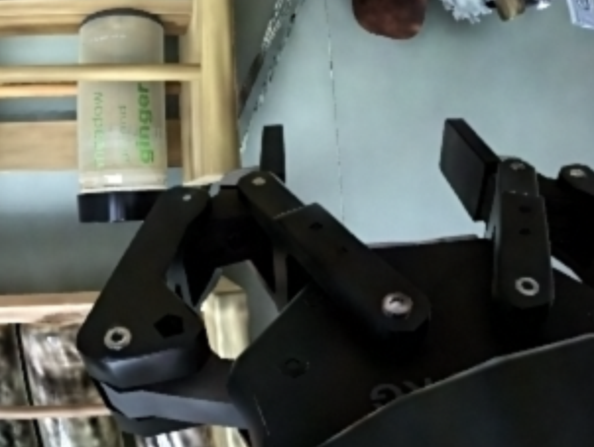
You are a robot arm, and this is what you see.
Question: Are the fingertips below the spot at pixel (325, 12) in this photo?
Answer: Yes.

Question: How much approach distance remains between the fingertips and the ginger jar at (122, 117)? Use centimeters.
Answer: Approximately 4.2 centimeters.

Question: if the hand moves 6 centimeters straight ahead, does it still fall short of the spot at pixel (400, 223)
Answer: Yes.

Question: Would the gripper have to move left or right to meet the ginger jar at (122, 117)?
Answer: Left.

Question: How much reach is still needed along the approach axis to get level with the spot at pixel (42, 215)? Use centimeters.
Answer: Approximately 6.6 centimeters.

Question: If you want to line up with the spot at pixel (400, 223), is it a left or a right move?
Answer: Right.

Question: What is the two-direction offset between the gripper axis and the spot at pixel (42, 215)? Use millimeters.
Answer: 177 millimeters to the left, 79 millimeters down.

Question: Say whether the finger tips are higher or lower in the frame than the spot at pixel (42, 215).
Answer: Higher.

